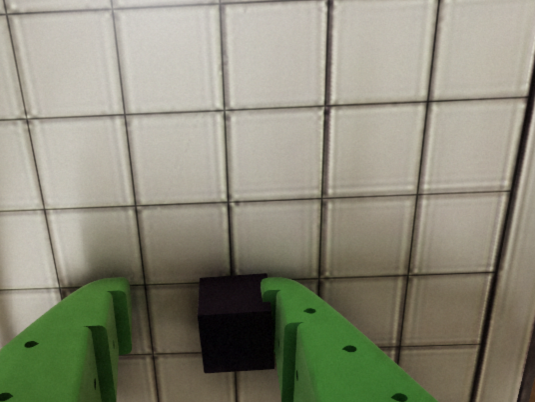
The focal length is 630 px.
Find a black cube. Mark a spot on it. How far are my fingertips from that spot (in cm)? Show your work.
Where the fingertips would meet: pixel (172, 299), depth ~ 10.1 cm
Black cube: pixel (225, 319), depth ~ 9.1 cm
Ahead = object depth - fingertip depth = 9.1 - 10.1 = -1.0 cm
Right of the fingertips ~ 0.8 cm
Down from the fingertips ~ 0.2 cm
Distance = sqrt(ahead**2 + right**2 + down**2) = sqrt((-1.0)**2 + 0.8**2 + 0.2**2) = 1.3 cm
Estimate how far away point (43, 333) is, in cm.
8.2
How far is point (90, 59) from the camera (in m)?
0.085
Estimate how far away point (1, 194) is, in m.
0.094
